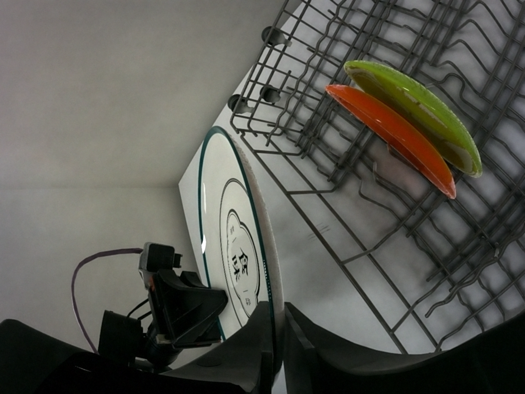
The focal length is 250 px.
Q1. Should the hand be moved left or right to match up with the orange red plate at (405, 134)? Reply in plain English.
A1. Right, as far as I can tell.

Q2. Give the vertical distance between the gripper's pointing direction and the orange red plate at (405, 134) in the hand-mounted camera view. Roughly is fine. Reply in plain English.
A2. 7 centimeters up relative to the gripper axis.

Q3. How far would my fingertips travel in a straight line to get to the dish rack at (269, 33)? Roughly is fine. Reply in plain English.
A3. About 33 centimeters.

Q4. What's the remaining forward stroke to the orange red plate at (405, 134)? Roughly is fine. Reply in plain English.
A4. Estimated 6 centimeters.

